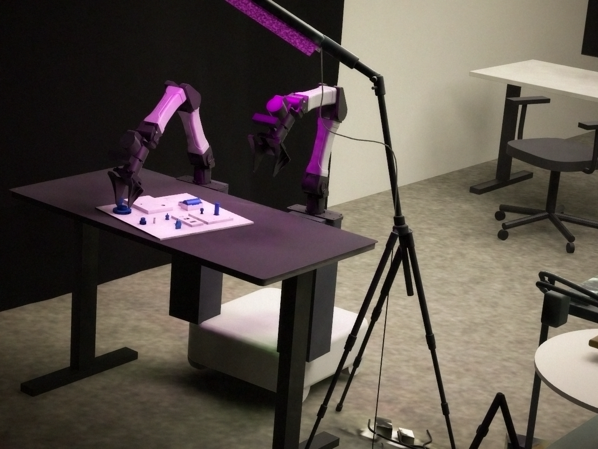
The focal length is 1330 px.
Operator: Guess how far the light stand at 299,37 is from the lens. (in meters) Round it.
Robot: 4.2 m.
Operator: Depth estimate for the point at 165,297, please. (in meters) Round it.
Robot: 5.9 m.
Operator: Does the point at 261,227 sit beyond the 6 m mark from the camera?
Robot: No.
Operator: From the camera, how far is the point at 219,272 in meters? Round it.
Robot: 5.0 m.
